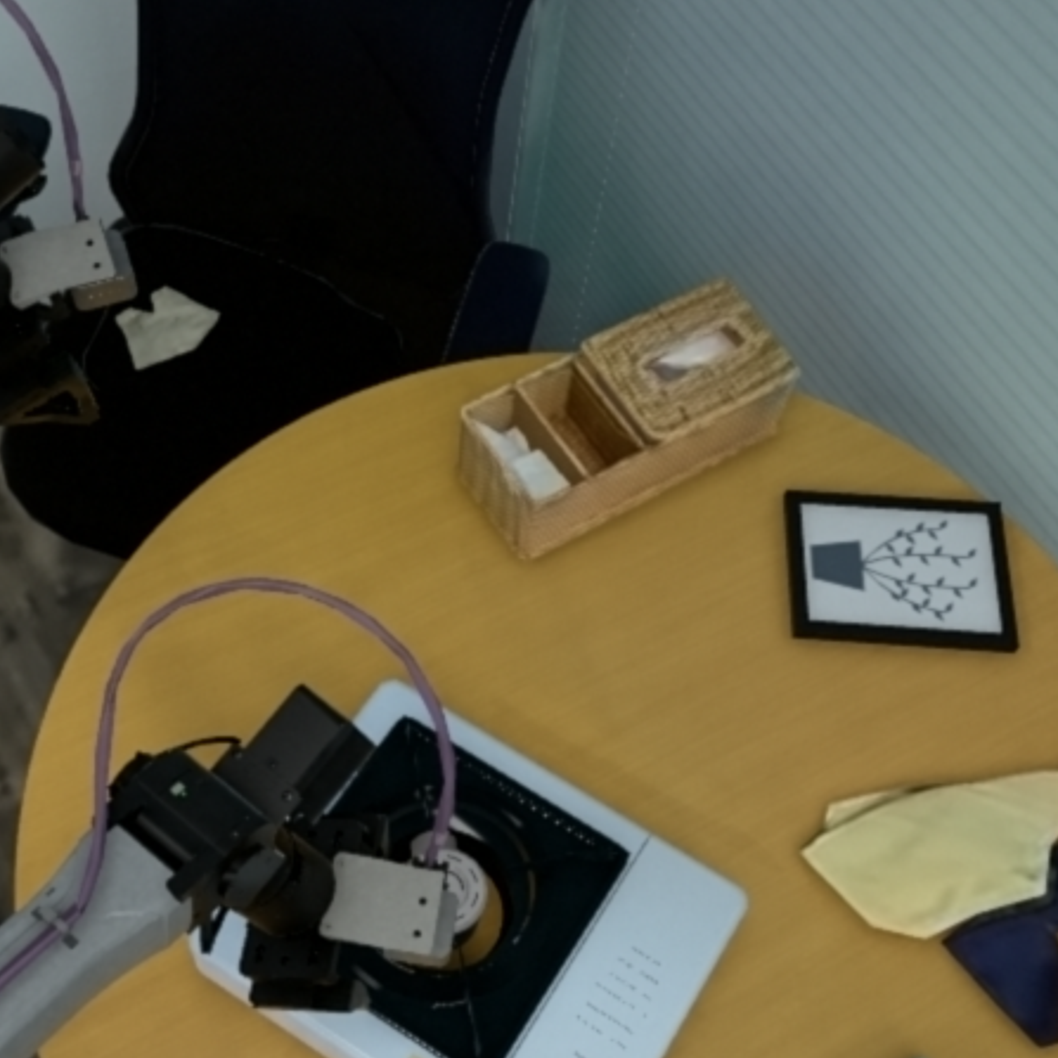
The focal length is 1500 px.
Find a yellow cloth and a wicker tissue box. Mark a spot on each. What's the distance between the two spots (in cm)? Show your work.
Yellow cloth: at (966, 850), depth ≈ 124.8 cm
Wicker tissue box: at (697, 427), depth ≈ 134.8 cm
Difference in the image plane ≈ 42.4 cm
Depth difference = 134.8 - 124.8 = 10.0 cm
Distance = √(difference in the image plane² + depth difference²) = √(42.4² + 10.0²) = 43.6 cm
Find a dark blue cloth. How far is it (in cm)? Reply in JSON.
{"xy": [1033, 988], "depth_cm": 120.4}
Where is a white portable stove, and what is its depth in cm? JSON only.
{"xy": [649, 936], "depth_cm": 113.0}
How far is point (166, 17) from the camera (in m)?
1.779
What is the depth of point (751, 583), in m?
1.384
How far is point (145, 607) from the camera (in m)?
1.320
